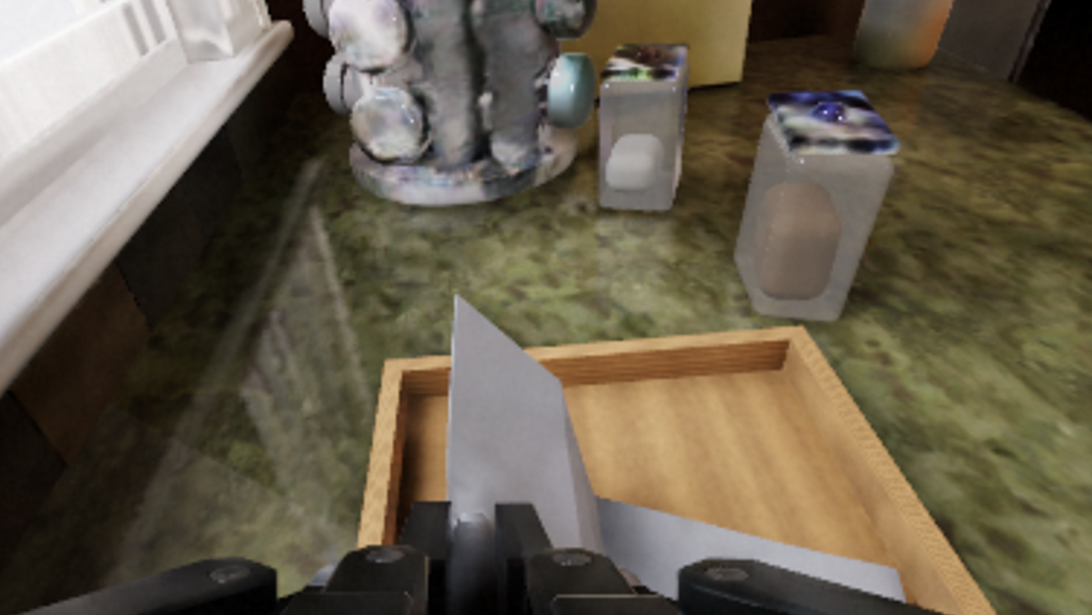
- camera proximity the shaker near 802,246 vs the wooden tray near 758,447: the wooden tray
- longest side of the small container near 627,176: 7.7 centimeters
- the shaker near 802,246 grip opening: 6.1 centimeters
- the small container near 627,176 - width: 4.8 centimeters
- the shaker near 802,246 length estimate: 10.5 centimeters
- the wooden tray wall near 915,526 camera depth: 19.7 centimeters
